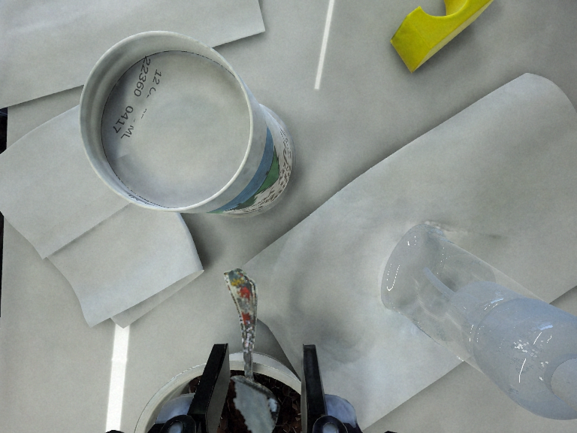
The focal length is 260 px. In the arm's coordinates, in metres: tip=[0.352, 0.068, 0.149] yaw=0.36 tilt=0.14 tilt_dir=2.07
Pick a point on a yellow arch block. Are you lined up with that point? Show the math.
Yellow arch block: pixel (434, 32)
Spot straight below the gripper: (275, 301)
Error right in the image ≈ 0.112 m
Error up in the image ≈ 0.193 m
Image right, in the arm's axes = (cos(yaw), sin(yaw)) = (cos(0.36), sin(0.36)) = (0.936, 0.352)
Image up, in the arm's axes = (-sin(yaw), cos(yaw)) = (-0.352, 0.936)
Move = error right × image right + error up × image up = 0.112 × (0.936, 0.352) + 0.193 × (-0.352, 0.936) = (0.037, 0.220) m
New position = tip + move = (0.352, 0.068) + (0.037, 0.220) = (0.389, 0.288) m
Distance to move = √(0.037² + 0.220²) = 0.223 m
Lined up (within 0.02 m)? 0.223 ≥ 0.02, so no
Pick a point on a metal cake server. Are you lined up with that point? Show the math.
Metal cake server: pixel (256, 402)
Spot straight below the gripper: (275, 301)
Error right in the image ≈ -0.014 m
Error up in the image ≈ -0.081 m
Image right, in the arm's axes = (cos(yaw), sin(yaw)) = (cos(0.36), sin(0.36)) = (0.936, 0.352)
Image up, in the arm's axes = (-sin(yaw), cos(yaw)) = (-0.352, 0.936)
Move = error right × image right + error up × image up = -0.014 × (0.936, 0.352) + (-0.081) × (-0.352, 0.936) = (0.015, -0.081) m
New position = tip + move = (0.352, 0.068) + (0.015, -0.081) = (0.367, -0.013) m
Distance to move = √(0.015² + (-0.081)²) = 0.082 m
Lined up (within 0.02 m)? 0.082 ≥ 0.02, so no
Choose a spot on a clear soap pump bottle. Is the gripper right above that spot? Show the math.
Clear soap pump bottle: pixel (436, 270)
Spot straight below the gripper: (275, 301)
Error right in the image ≈ 0.102 m
Error up in the image ≈ 0.038 m
Image right, in the arm's axes = (cos(yaw), sin(yaw)) = (cos(0.36), sin(0.36)) = (0.936, 0.352)
Image up, in the arm's axes = (-sin(yaw), cos(yaw)) = (-0.352, 0.936)
Move = error right × image right + error up × image up = 0.102 × (0.936, 0.352) + 0.038 × (-0.352, 0.936) = (0.082, 0.071) m
New position = tip + move = (0.352, 0.068) + (0.082, 0.071) = (0.434, 0.139) m
Distance to move = √(0.082² + 0.071²) = 0.108 m
Lined up (within 0.02 m)? 0.108 ≥ 0.02, so no
